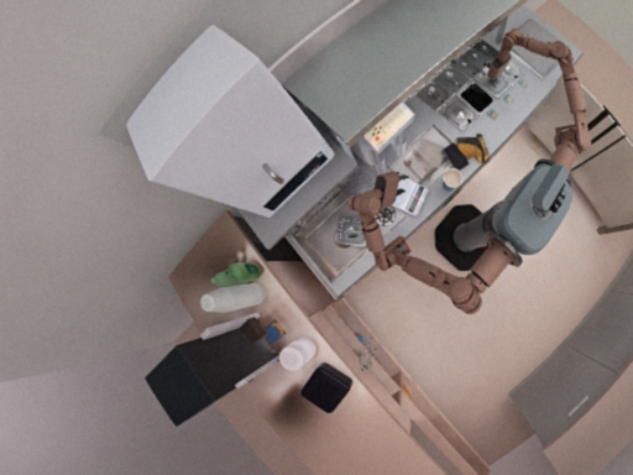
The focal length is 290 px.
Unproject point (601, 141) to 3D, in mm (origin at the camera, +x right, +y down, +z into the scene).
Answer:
(1716, -577, 1042)

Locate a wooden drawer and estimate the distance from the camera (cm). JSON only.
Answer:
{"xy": [362, 375], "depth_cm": 131.5}

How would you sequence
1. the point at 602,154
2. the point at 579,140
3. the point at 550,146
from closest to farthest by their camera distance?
the point at 579,140 → the point at 602,154 → the point at 550,146

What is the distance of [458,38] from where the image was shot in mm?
800

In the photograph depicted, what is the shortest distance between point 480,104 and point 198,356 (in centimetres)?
181.8

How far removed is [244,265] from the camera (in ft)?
4.266

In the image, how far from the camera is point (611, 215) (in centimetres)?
129.8

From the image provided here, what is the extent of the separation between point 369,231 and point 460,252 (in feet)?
4.125

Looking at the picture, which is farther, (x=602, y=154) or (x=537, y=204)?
(x=602, y=154)

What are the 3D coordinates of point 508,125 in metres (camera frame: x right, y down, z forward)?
(1.013, -0.590, 1.195)

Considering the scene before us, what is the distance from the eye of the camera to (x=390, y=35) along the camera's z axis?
88.0 centimetres

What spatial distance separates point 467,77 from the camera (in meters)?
1.269

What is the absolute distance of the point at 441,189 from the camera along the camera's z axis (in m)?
1.292

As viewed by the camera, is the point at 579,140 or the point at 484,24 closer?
the point at 579,140

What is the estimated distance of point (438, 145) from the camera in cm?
132.6

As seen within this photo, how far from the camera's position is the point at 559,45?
60.0cm

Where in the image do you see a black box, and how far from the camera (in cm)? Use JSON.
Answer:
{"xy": [189, 393], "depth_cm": 83.3}

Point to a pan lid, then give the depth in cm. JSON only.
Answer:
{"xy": [497, 84], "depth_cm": 115.6}

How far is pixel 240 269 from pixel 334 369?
0.634 metres

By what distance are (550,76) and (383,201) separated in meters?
1.398
